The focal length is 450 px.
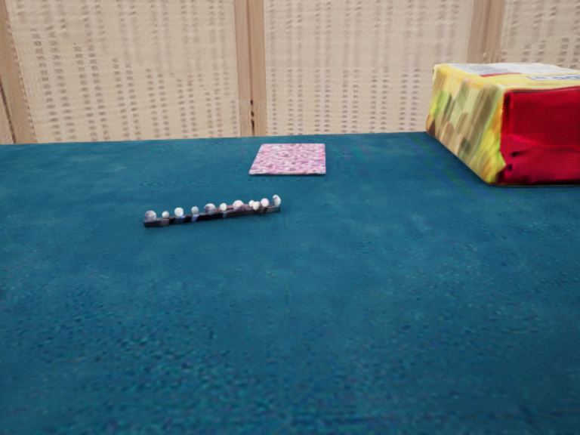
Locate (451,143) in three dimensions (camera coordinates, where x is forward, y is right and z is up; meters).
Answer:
(0.377, 0.135, 0.062)

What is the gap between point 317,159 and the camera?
14.31 inches

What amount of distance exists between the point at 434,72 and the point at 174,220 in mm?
299

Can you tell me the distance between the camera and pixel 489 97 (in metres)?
0.298

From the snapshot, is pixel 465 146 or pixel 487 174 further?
pixel 465 146

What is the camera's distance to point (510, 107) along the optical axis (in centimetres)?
28.0

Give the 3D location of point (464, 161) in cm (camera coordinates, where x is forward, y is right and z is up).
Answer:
(34.4, 13.3, 4.2)

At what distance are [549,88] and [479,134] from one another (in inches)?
2.03

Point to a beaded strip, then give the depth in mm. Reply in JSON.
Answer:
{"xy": [263, 204], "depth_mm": 265}

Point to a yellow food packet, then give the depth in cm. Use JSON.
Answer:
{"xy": [532, 148], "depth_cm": 28.8}

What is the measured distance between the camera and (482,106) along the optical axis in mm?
310

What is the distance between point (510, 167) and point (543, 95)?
47mm

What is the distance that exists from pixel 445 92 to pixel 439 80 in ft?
0.084

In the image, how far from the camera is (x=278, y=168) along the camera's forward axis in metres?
0.345

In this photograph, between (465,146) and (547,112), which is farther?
(465,146)

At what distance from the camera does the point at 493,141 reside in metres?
0.293

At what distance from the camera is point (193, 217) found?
0.842ft

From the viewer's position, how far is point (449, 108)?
0.380 meters
